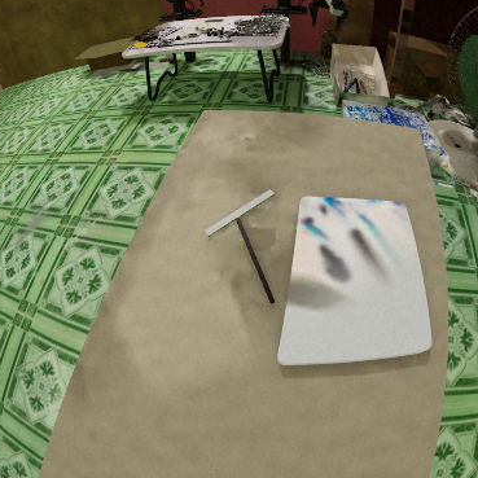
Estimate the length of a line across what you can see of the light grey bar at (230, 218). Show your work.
Physical span ≈ 13.4 cm
Edges: (206, 234), (272, 191)
Span in the image = √((272 − 206)² + (234 − 191)²) = 79 px
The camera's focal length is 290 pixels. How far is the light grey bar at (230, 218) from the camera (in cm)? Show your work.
Distance from the camera = focal length × physical span / span in the image = 290 × 13.4 / 79 = 49.2 cm
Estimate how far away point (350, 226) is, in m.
0.410
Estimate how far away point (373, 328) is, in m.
0.323
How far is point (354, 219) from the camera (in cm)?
41.6
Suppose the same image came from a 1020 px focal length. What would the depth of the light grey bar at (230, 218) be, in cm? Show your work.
Distance from the camera = focal length × physical span / span in the image = 1020 × 13.4 / 79 = 173.0 cm
